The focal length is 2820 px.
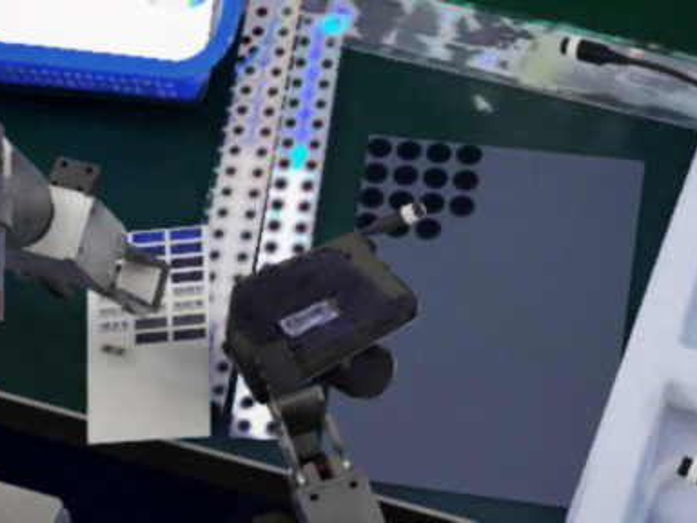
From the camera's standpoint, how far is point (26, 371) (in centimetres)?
184.8

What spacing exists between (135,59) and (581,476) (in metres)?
0.41

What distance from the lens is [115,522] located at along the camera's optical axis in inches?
86.05

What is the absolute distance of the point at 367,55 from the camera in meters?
1.97

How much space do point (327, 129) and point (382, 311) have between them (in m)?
0.26

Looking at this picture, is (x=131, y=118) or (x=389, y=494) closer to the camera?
(x=389, y=494)

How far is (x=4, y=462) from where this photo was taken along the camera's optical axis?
222.1cm

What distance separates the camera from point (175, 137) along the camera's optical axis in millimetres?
1943

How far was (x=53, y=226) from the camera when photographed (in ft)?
5.25

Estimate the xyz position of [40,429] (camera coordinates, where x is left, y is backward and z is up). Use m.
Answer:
(0.203, -1.859, -0.111)

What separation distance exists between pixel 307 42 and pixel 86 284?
38.0 centimetres

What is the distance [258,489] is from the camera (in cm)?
182.4

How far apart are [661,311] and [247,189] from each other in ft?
1.02

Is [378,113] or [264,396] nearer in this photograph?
[264,396]

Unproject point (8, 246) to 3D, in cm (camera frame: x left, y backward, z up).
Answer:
(19.0, -157.7, 0.9)

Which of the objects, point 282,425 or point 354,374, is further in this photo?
point 354,374

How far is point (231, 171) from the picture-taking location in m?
1.92
